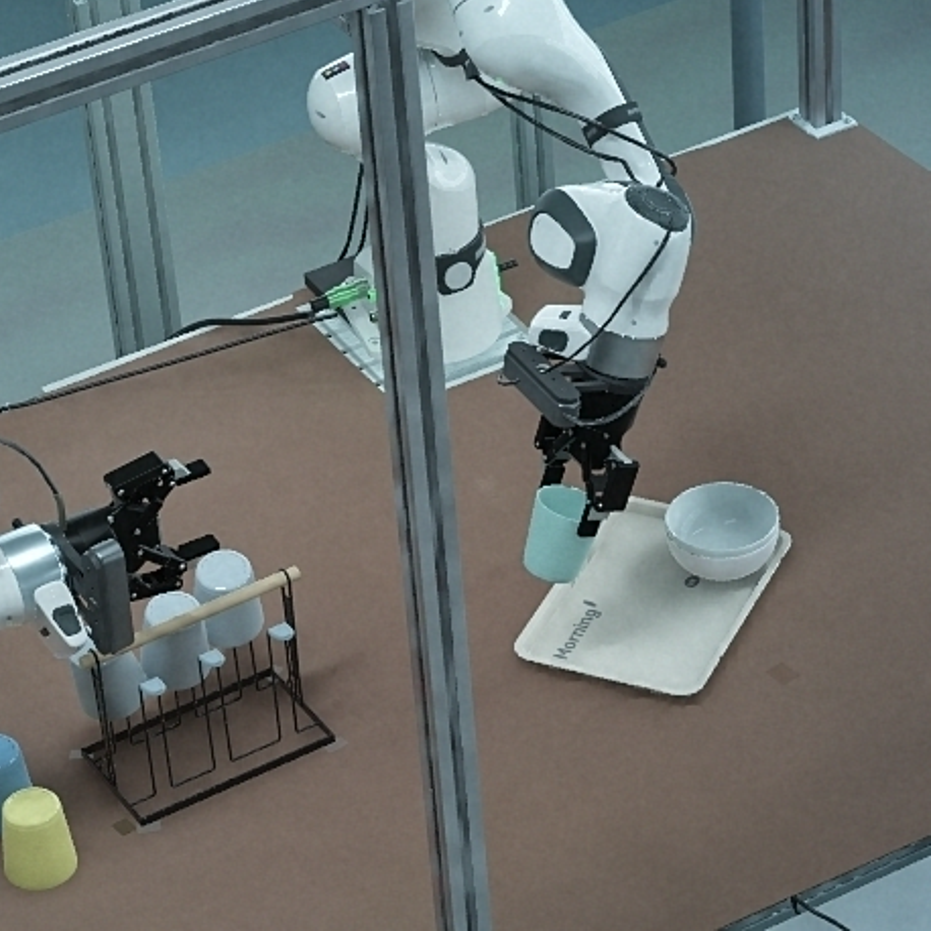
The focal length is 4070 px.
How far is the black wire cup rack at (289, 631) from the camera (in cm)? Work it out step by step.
Actual size ≈ 24.4 cm
Opposite edges: (81, 752), (298, 660)
Apparent size = sqrt((298 - 81)^2 + (752 - 660)^2) = 236 px
Distance = focal length * actual size / apparent size = 4070 * 24.4 / 236 = 420.8 cm
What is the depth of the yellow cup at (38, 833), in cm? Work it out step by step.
Actual size ≈ 10.3 cm
Opposite edges: (35, 787), (42, 889)
Apparent size = sqrt((42 - 35)^2 + (889 - 787)^2) = 102 px
Distance = focal length * actual size / apparent size = 4070 * 10.3 / 102 = 411.0 cm
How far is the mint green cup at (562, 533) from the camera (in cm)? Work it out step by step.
Actual size ≈ 10.3 cm
Opposite edges: (552, 583), (572, 487)
Apparent size = sqrt((572 - 552)^2 + (583 - 487)^2) = 98 px
Distance = focal length * actual size / apparent size = 4070 * 10.3 / 98 = 427.8 cm
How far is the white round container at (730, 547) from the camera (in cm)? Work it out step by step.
Actual size ≈ 12.0 cm
Opposite edges: (665, 531), (778, 531)
Apparent size = 778 - 665 = 113 px
Distance = focal length * actual size / apparent size = 4070 * 12.0 / 113 = 432.2 cm
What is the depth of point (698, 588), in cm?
434.1
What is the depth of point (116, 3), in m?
4.800
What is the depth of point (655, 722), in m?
4.178
